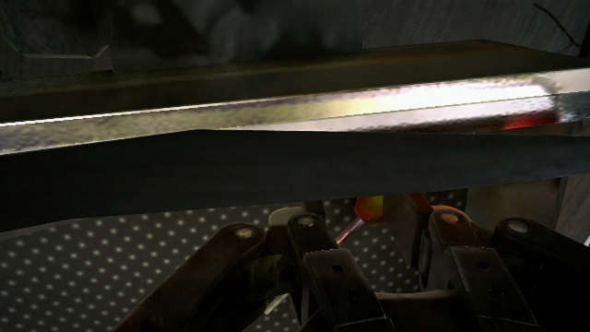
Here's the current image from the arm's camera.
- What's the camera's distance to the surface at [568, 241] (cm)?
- 11.1 cm
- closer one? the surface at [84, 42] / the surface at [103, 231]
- The surface at [84, 42]
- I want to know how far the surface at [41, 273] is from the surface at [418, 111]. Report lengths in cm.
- 17.7 cm
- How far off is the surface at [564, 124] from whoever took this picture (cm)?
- 13.9 cm
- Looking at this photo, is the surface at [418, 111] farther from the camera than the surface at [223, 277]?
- Yes
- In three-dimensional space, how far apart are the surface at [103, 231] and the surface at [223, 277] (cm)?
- 10.6 cm
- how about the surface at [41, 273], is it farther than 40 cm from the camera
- No
